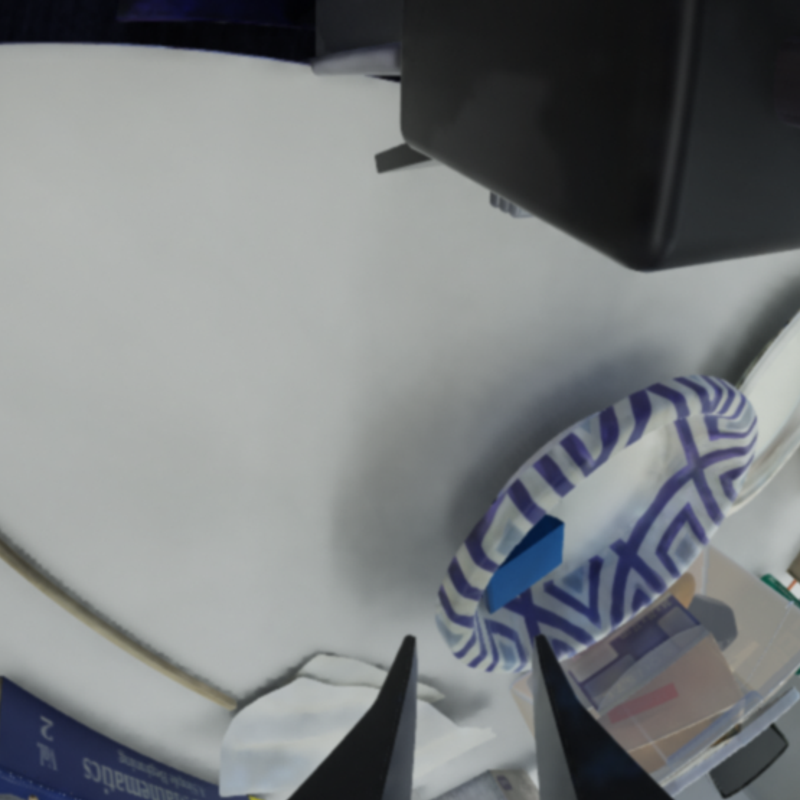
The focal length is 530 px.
- What planar nudge makes the fingers point straight at the spot at pixel (513, 655)? (Unit: meters)
- 0.017 m to the right and 0.052 m down, roughly.
- In which lateral direction, left or right, does the spot at pixel (450, 744) sit relative to the gripper?
- Left.
- How far ahead along the tool axis is the spot at pixel (450, 744) from the TCP? (Unit: meters)
- The spot at pixel (450, 744): 0.109 m.
- Find how much the spot at pixel (450, 744) is above or below the end effector axis, per the wrist camera. (Unit: meters)
- A correction of 0.185 m down.
- Looking down the gripper's axis, how far ahead of the tips is the spot at pixel (513, 655)? (Unit: meters)
- Something like 0.055 m.
